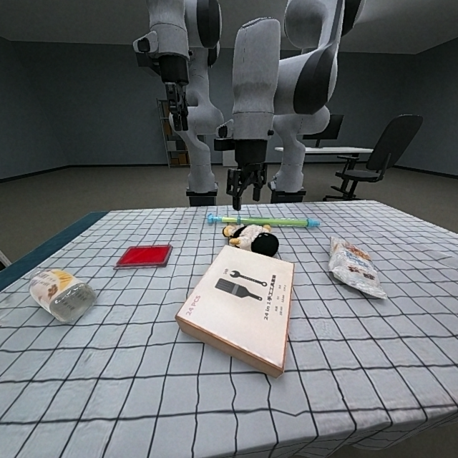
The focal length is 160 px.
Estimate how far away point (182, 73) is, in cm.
42.0
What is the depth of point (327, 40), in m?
0.31
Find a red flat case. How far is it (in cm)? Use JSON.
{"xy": [152, 256], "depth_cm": 43.4}
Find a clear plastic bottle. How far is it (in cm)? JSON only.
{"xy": [57, 285], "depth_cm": 28.8}
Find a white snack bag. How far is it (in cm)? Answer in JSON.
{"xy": [358, 268], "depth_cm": 36.8}
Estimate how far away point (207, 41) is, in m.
0.45
